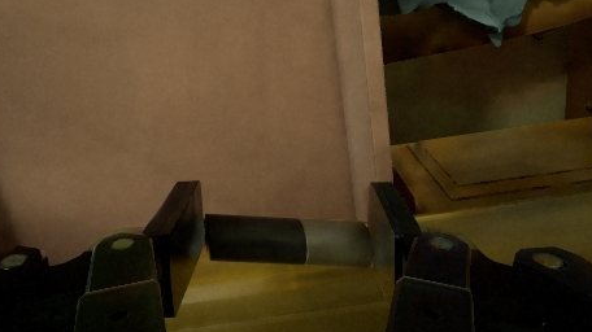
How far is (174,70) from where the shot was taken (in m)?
0.326

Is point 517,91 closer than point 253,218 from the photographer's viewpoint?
No

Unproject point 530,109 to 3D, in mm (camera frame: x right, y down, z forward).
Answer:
(509, -123, 991)

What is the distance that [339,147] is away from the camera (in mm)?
352

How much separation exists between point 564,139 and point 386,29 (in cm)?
26.6

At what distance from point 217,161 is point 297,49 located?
0.105 metres

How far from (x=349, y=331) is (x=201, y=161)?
0.623 feet

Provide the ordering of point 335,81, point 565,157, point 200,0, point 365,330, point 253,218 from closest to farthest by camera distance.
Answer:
point 253,218
point 365,330
point 565,157
point 200,0
point 335,81

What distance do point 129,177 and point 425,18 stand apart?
35.4 centimetres

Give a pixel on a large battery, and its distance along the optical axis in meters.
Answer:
(220, 240), 0.130 meters

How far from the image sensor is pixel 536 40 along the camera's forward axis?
93.7cm

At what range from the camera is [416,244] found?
0.308 ft

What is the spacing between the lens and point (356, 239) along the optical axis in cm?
13.1

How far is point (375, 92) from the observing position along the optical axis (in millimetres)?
224

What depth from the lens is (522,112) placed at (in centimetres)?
99.3

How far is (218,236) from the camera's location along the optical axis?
0.426 ft

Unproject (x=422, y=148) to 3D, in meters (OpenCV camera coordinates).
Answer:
(0.085, -0.012, 0.308)

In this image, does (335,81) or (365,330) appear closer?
(365,330)
